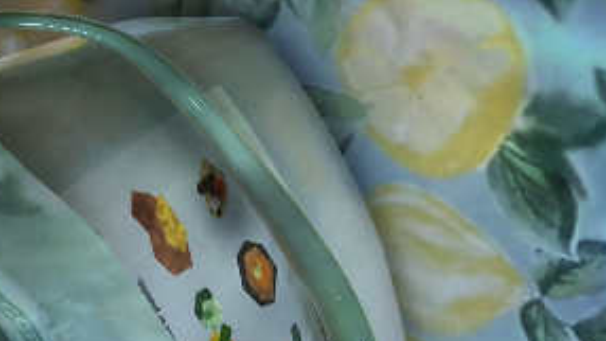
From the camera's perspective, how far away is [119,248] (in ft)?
1.41

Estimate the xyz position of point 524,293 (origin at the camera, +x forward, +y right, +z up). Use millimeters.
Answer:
(529, 83, -46)

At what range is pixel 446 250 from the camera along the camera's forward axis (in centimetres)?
54.1

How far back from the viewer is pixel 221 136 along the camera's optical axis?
0.46 metres

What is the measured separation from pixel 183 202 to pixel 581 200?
143mm

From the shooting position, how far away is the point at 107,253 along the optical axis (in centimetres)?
38.7

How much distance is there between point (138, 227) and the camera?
440 mm

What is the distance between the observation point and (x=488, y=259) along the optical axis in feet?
1.74

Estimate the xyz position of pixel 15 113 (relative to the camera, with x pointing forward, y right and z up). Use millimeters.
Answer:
(430, -87, 17)

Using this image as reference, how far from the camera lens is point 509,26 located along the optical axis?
0.48 meters

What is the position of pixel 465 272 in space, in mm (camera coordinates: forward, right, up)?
(540, 62, -39)

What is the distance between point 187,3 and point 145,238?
14.5 centimetres

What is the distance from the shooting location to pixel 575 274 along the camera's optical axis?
514 millimetres

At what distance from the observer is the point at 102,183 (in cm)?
43.7
